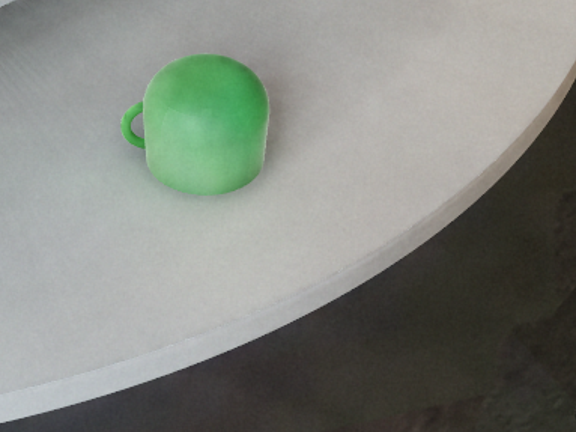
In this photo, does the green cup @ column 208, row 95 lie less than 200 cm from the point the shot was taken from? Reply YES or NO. YES.
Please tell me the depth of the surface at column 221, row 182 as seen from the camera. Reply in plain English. I'd say 89.1 cm.
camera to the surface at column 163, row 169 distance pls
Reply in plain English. 89.3 cm from the camera.
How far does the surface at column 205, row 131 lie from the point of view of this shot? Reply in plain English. I'd estimate 86.9 cm.
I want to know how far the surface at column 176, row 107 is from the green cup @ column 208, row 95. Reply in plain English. Approximately 1.6 cm.
